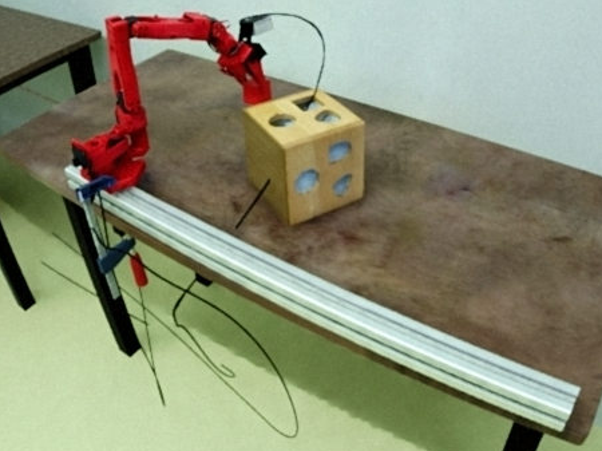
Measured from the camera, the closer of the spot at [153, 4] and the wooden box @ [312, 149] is the wooden box @ [312, 149].
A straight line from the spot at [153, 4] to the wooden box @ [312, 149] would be 88 cm long.
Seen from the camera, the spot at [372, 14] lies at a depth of 109 cm.
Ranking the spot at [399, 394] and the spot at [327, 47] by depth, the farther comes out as the spot at [399, 394].
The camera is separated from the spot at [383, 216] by 90 cm.
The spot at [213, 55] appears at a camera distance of 142 cm.
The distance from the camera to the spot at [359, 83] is 120 cm.
